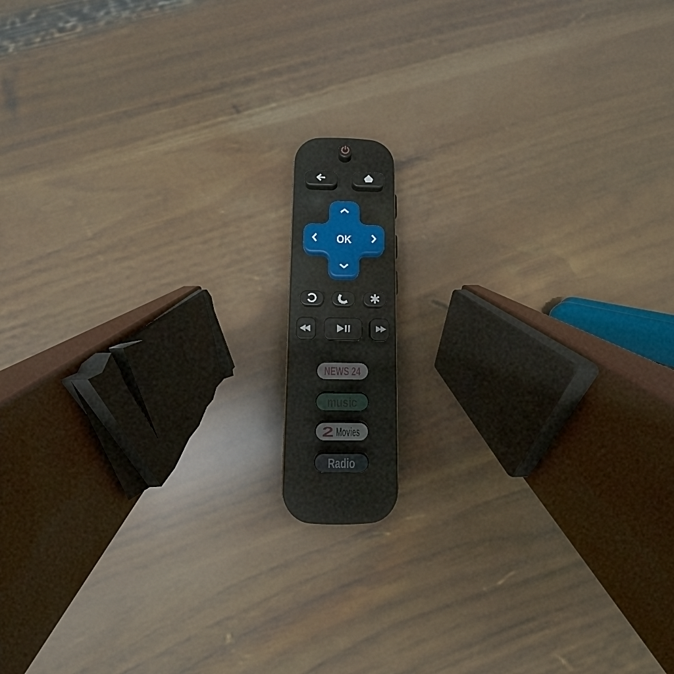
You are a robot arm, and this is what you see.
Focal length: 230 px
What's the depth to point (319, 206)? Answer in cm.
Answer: 9 cm.
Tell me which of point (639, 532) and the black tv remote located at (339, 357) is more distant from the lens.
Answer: The black tv remote located at (339, 357).
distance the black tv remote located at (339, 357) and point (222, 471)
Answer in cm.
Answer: 7 cm.
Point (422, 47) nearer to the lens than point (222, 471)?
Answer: No.
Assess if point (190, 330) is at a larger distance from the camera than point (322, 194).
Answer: No.
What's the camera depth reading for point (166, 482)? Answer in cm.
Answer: 9 cm.
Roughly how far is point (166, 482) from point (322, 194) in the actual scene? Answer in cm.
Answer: 13 cm.
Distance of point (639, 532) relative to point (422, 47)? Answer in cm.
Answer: 19 cm.
